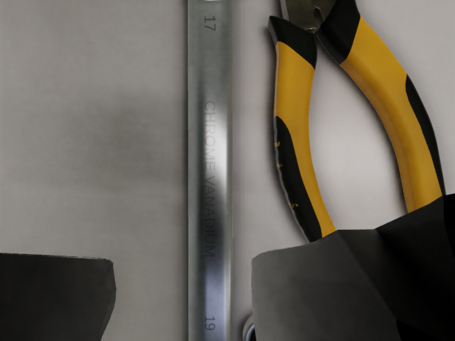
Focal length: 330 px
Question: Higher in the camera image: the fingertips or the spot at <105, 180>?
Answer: In the camera image, the spot at <105, 180> appears higher than the fingertips.

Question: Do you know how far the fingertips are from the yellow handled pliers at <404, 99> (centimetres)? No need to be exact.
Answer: Approximately 10 cm.

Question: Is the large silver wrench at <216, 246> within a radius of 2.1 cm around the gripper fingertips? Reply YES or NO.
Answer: NO.

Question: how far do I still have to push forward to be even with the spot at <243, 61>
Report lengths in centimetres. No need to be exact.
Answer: Approximately 8 cm.

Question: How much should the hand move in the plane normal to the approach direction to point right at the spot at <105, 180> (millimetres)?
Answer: You'd move 39 mm to the left and 11 mm down.

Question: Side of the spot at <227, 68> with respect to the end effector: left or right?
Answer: Right, as far as I can tell.

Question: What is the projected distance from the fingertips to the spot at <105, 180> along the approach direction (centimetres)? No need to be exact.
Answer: Roughly 6 cm ahead of the tips.

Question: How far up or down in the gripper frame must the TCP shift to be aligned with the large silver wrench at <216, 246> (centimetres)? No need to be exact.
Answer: It's 3 cm down.

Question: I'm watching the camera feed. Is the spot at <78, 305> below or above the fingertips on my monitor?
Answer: In the 2D image, the spot at <78, 305> is below the fingertips.

